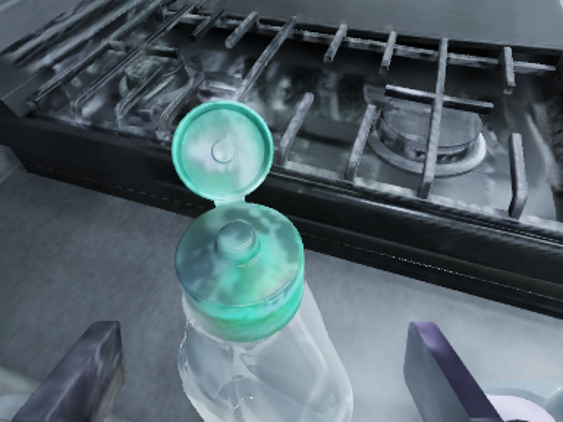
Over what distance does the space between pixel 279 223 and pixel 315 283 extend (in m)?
0.254

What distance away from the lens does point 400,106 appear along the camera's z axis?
380mm

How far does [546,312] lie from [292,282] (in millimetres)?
344

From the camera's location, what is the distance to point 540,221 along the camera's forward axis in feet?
0.887

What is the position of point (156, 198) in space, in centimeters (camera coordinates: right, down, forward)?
(-13.3, -1.3, 39.9)

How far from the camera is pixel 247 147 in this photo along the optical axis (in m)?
0.104

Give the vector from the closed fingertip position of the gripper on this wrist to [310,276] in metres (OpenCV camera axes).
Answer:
(0.031, 0.022, 0.219)

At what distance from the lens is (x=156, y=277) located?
1.133 feet

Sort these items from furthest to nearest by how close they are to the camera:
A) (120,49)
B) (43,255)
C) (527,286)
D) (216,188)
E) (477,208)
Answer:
(120,49) → (43,255) → (527,286) → (477,208) → (216,188)

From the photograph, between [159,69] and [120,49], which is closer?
[159,69]

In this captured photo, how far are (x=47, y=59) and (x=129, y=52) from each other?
0.084m

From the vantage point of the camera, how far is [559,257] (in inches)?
10.79

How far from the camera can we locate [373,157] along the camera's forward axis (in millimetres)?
370

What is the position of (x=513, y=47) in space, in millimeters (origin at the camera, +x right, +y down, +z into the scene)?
(254, -179, 417)

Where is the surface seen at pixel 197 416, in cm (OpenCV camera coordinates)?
(-6.1, 14.8, 27.1)

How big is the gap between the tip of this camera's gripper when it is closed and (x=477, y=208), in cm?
21.6

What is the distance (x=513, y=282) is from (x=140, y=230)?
0.344 m

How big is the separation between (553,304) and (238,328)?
1.109 feet

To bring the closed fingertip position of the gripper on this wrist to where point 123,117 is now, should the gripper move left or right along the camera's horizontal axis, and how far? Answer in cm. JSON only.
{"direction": "left", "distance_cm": 13.8}

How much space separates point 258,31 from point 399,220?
31.7 centimetres

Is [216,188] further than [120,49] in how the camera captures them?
No

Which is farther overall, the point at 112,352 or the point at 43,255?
the point at 43,255

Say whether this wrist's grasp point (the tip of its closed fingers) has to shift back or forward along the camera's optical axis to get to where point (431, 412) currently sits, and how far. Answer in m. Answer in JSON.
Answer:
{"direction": "back", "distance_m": 0.031}

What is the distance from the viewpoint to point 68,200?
1.337 ft

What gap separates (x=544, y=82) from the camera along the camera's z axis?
0.442 meters

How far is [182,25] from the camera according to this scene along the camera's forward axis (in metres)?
0.554

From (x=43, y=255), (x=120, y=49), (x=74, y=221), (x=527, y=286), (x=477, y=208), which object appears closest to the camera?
(x=477, y=208)
